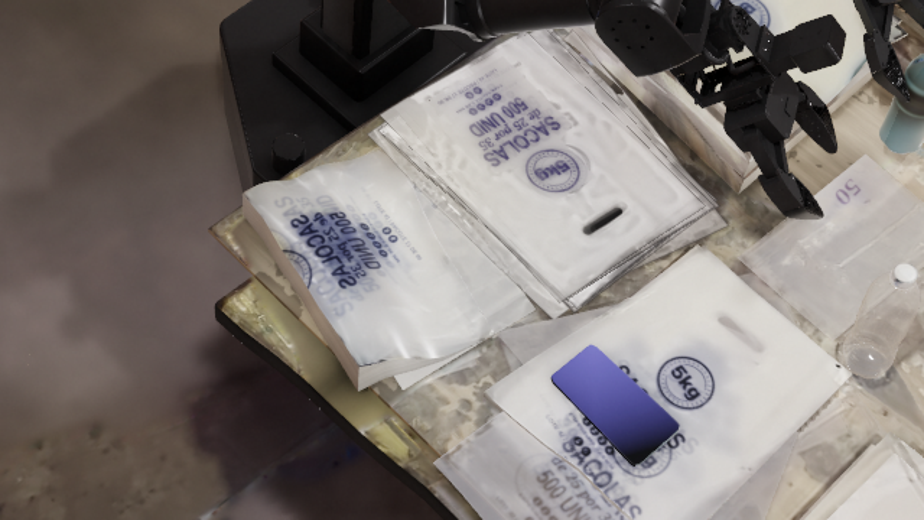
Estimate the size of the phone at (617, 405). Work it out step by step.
Real span ≈ 15.1 cm
Opposite edges: (572, 358), (659, 449)
Apparent span = sqrt((659 - 572)^2 + (449 - 358)^2) = 126 px
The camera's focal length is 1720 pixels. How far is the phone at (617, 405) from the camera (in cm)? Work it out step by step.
Distance = focal length * real span / apparent span = 1720 * 15.1 / 126 = 206.1 cm
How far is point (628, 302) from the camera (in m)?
2.123
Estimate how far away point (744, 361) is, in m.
2.089
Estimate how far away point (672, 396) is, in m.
2.059
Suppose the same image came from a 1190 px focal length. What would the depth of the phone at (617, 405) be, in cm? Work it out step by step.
Distance = focal length * real span / apparent span = 1190 * 15.1 / 126 = 142.6 cm
